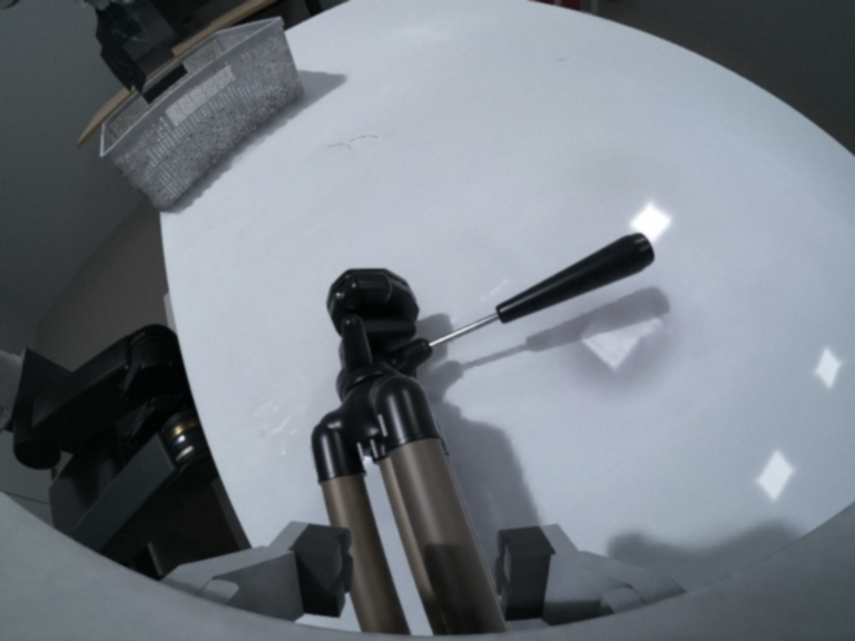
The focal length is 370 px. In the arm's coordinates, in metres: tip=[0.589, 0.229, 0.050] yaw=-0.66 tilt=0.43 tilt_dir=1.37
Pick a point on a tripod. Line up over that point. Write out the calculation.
Tripod: pixel (369, 423)
Where the gripper would land: (447, 537)
Error right in the picture ≈ -0.036 m
Error up in the picture ≈ 0.045 m
Picture right, in the arm's axes = (cos(yaw), sin(yaw)) = (cos(-0.66), sin(-0.66)) = (0.790, -0.613)
Picture up, in the arm's axes = (-sin(yaw), cos(yaw)) = (0.613, 0.790)
Move = error right × picture right + error up × picture up = -0.036 × (0.790, -0.613) + 0.045 × (0.613, 0.790) = (-0.001, 0.058) m
Goal = tip + move = (0.589, 0.229) + (-0.001, 0.058) = (0.588, 0.287) m
Distance to move = √((-0.001)² + 0.058²) = 0.058 m
Already lined up (within 0.02 m)? 0.058 ≥ 0.02, so no
